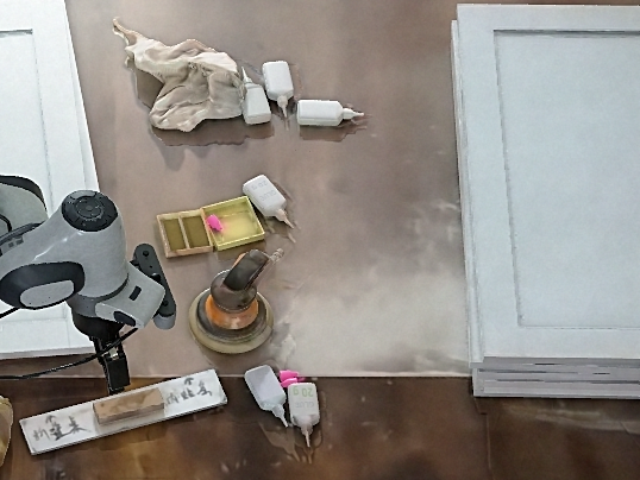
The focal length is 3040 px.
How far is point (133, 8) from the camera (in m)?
4.685
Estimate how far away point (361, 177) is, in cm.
449.5
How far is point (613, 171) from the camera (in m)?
4.383
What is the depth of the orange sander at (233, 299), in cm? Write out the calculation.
Actual size ~ 14.4 cm
Edge pixels: (226, 352), (240, 254)
Apparent size = sqrt((240 - 226)**2 + (352 - 254)**2) = 99 px
Depth = focal length * actual size / apparent size = 3040 * 14.4 / 99 = 442.2 cm
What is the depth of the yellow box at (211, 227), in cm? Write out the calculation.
Actual size ~ 14.6 cm
Edge pixels: (162, 238), (257, 217)
Apparent size = sqrt((257 - 162)**2 + (238 - 217)**2) = 97 px
Depth = focal length * actual size / apparent size = 3040 * 14.6 / 97 = 457.6 cm
